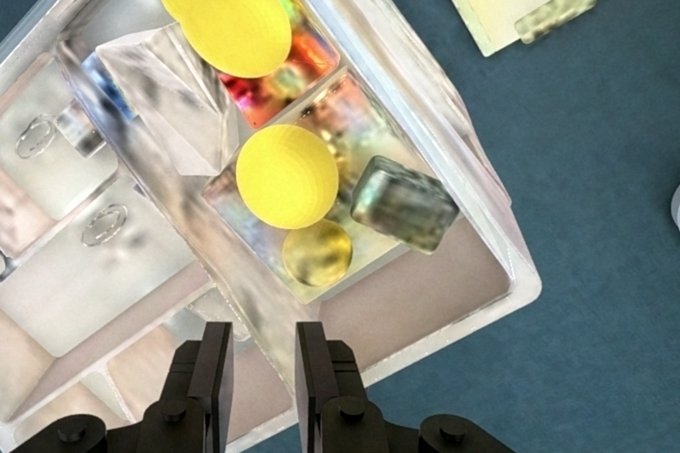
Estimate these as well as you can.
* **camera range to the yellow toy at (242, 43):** 0.165 metres.
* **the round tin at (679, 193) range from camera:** 0.389 metres.
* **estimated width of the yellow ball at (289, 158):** 0.031 metres.
